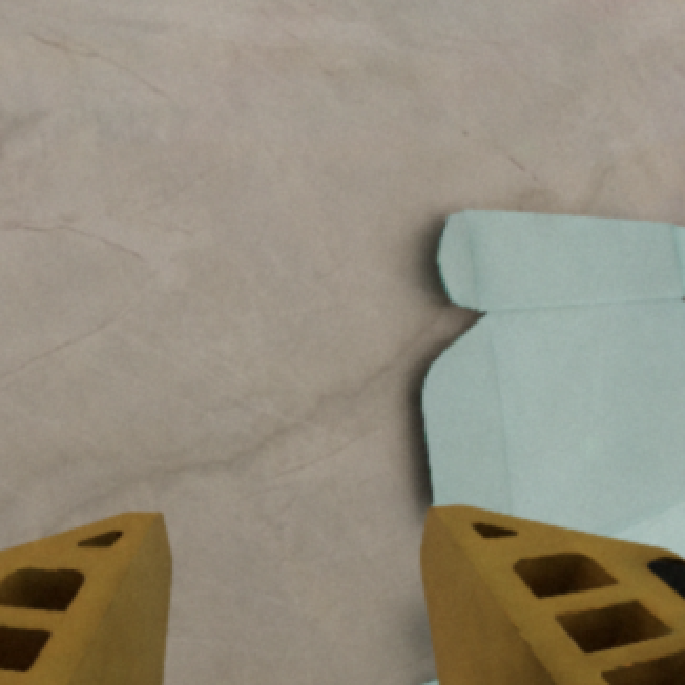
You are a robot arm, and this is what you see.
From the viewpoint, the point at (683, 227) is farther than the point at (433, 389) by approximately 86 millimetres.
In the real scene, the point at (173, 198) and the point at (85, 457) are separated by 83 millimetres, point to point.
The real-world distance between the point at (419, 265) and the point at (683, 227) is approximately 177 millimetres.
